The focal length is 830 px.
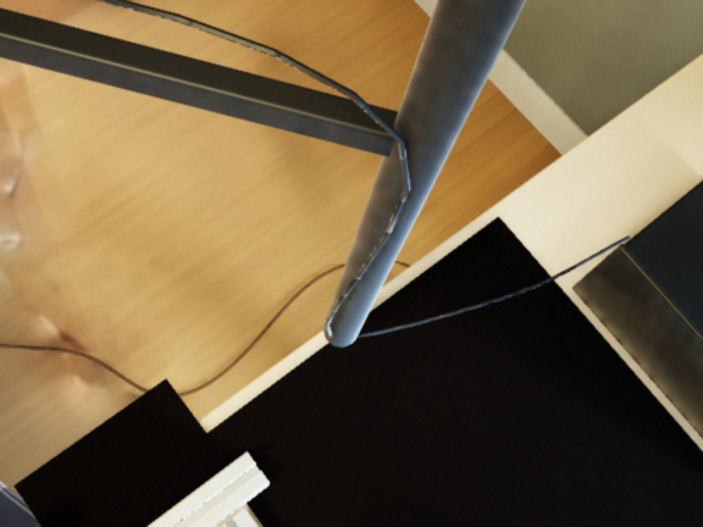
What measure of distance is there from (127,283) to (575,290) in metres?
0.99

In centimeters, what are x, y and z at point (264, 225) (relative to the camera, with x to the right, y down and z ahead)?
(-18.1, -8.0, 173.1)

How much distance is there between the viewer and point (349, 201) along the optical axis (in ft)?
5.82

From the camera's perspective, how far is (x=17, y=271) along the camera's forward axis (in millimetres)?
1634

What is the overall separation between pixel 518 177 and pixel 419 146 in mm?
1453

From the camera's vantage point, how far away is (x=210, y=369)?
5.299 feet

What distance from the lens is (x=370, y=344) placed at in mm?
916

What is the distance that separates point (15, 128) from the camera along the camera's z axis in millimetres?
1735

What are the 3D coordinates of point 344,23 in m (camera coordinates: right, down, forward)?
(-0.015, -0.555, 1.927)

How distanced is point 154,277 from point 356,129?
1.28m

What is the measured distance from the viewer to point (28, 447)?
1.53m

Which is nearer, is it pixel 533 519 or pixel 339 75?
pixel 533 519

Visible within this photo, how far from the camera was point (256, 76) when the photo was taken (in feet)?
1.49

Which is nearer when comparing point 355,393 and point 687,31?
point 355,393

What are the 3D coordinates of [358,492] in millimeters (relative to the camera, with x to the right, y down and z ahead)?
(7, 237, 860)

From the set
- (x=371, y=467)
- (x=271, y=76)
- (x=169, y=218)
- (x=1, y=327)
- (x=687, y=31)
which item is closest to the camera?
(x=371, y=467)

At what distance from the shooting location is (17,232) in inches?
65.38

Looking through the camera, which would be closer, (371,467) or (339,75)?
(371,467)

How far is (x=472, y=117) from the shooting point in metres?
1.89

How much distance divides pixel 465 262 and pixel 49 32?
607 mm

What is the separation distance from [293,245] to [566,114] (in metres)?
0.66

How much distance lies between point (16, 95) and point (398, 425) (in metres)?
1.26

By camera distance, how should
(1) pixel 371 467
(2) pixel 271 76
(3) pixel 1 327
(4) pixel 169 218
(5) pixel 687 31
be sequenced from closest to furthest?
1. (1) pixel 371 467
2. (5) pixel 687 31
3. (3) pixel 1 327
4. (4) pixel 169 218
5. (2) pixel 271 76
